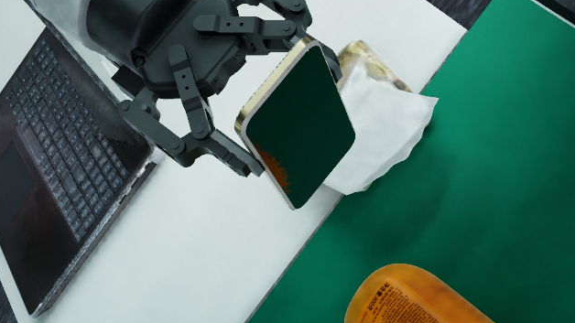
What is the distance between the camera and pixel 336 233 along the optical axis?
0.930 metres

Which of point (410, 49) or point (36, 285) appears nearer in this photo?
point (410, 49)

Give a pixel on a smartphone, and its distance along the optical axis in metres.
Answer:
(286,111), 0.637 metres

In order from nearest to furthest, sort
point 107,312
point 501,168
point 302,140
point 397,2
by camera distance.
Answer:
point 302,140 → point 501,168 → point 397,2 → point 107,312

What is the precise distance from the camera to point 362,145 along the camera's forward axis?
2.879 ft

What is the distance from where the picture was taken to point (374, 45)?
0.986 m

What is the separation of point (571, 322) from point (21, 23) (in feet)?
3.340

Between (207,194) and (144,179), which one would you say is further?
(144,179)

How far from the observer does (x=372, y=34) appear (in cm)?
99.3

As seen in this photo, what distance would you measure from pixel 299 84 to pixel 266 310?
0.377 m

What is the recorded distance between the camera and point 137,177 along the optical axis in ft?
3.761

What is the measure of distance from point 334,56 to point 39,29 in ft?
2.909

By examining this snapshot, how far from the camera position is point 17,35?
4.912 ft

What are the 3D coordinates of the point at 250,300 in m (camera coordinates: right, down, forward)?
(-0.036, 0.134, 0.980)

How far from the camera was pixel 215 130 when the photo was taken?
26.05 inches

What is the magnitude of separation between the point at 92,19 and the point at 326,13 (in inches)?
15.54

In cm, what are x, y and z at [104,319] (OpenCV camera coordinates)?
(-20.1, 17.4, 112.4)

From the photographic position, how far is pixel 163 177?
114.1cm
